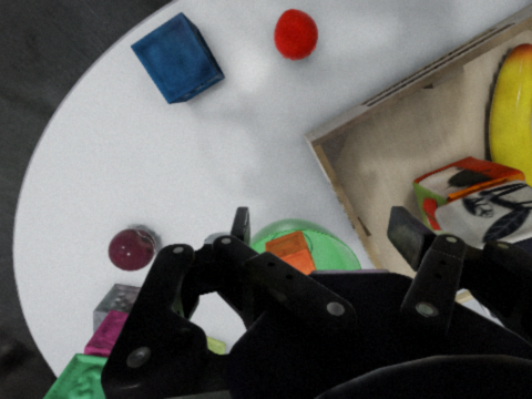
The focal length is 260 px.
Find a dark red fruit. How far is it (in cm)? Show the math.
Pixel: (142, 246)
Opposite edges: (131, 228), (131, 271)
Size in pixels = 271 - 228 = 43 px
True size ≈ 5.2 cm
Distance = focal length · true size / size in pixels = 260 · 5.2 / 43 = 31.4 cm
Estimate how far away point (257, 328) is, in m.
0.074
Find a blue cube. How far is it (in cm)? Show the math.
Pixel: (176, 64)
Opposite edges: (157, 27), (201, 92)
Size in pixels = √((201 - 157)² + (92 - 27)²) = 78 px
True size ≈ 7.3 cm
Distance = focal length · true size / size in pixels = 260 · 7.3 / 78 = 24.3 cm
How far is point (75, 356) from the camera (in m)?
0.280
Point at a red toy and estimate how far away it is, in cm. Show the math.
Pixel: (295, 34)
Opposite edges: (274, 34), (318, 34)
Size in pixels = 318 - 274 = 44 px
True size ≈ 4.1 cm
Distance = focal length · true size / size in pixels = 260 · 4.1 / 44 = 24.2 cm
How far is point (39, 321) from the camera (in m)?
0.403
